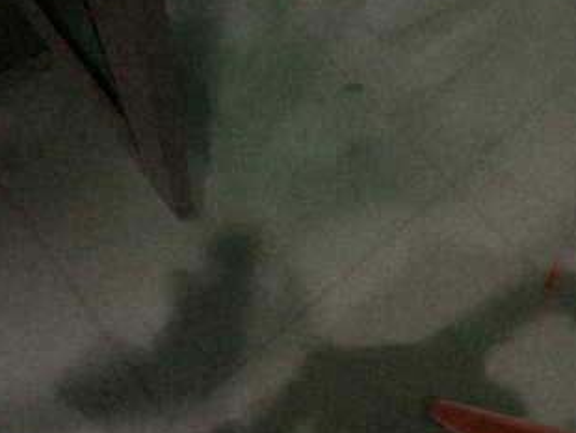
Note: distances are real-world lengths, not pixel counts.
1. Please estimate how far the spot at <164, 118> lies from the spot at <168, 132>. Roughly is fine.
Somewhere around 2 cm.
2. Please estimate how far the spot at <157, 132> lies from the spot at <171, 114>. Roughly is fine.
Somewhere around 2 cm.
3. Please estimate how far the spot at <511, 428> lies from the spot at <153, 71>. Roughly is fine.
Somewhere around 44 cm.
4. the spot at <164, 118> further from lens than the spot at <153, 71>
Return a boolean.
true
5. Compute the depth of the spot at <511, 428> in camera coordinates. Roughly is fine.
It's roughly 42 cm from the lens.
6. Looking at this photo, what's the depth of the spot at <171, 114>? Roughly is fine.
The depth is 33 cm.
